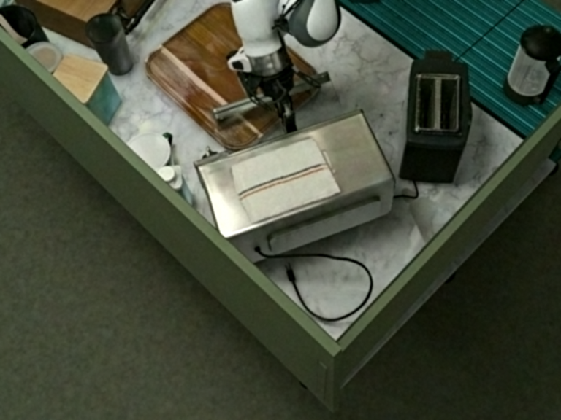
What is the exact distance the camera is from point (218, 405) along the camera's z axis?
236.0 cm

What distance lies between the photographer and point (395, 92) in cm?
180.9

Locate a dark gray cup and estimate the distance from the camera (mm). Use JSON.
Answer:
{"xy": [119, 61], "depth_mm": 1825}

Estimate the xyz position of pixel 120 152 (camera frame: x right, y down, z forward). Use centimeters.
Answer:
(-27.9, -10.0, 125.0)

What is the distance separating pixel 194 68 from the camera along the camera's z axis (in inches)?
73.26

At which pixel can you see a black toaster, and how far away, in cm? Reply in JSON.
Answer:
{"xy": [429, 133], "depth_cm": 154.3}

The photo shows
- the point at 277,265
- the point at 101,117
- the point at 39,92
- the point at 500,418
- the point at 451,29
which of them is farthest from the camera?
the point at 500,418

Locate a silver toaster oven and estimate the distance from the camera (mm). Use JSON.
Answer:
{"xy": [315, 116], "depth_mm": 1742}

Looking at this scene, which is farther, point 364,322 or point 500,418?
point 500,418

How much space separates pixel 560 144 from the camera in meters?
2.682

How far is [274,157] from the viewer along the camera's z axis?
151.0 centimetres

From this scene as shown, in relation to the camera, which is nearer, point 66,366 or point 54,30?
point 54,30

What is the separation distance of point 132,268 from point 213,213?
119.4 cm

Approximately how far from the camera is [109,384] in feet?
7.911

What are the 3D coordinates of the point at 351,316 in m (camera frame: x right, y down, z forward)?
(0.156, 0.232, 1.573)

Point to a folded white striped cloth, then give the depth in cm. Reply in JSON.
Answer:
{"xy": [305, 176], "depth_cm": 148.7}

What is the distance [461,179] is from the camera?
169.5cm

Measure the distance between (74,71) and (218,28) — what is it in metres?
0.407

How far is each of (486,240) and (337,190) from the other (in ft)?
4.074

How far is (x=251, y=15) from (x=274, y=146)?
0.278 m

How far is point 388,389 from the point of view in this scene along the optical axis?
234.5cm
